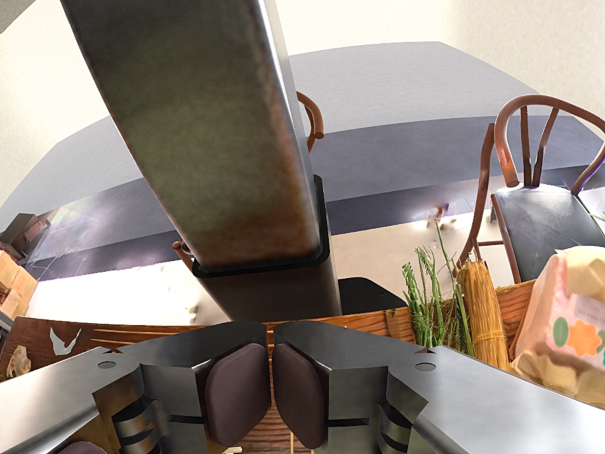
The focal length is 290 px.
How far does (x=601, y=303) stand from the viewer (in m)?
0.14

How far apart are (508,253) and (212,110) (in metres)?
0.73

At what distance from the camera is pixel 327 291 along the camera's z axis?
293 mm

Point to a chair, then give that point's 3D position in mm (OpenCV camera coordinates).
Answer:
[532, 225], at (637, -9, 623)

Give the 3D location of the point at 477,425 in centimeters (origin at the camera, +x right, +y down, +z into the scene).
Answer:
(2.7, 3.0, 3.1)

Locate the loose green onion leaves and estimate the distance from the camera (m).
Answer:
[412,299], 0.246 m

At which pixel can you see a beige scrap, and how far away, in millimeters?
(19, 355), 232 millimeters

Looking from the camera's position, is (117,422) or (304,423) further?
(304,423)

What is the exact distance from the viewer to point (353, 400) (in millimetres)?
62

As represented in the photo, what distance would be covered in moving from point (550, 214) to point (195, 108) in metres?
0.93

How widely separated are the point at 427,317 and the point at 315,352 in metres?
0.19

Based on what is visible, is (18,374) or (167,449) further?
(18,374)

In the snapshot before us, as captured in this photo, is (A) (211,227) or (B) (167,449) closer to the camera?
(B) (167,449)

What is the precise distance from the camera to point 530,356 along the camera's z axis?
15.9 centimetres

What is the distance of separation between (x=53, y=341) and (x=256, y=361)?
397mm

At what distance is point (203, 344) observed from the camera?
79 mm

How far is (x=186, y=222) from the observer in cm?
22.7

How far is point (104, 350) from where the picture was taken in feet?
0.20

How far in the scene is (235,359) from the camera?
7.4 cm

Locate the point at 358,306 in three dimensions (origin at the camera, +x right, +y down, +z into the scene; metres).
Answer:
(0.158, 0.222, 0.779)
